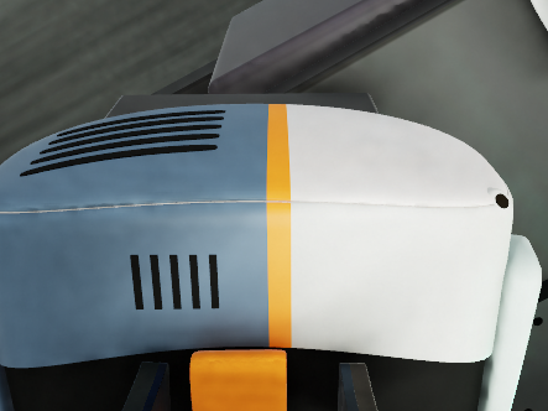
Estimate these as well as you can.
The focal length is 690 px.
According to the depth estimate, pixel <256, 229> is 17.3 cm from the camera.
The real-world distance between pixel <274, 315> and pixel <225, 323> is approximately 1.3 cm.
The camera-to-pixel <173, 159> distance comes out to 18.8 cm.
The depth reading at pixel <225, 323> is 18.4 cm.
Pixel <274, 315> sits 18.3 cm from the camera.
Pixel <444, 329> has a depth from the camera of 19.1 cm.
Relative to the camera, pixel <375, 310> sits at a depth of 18.4 cm.
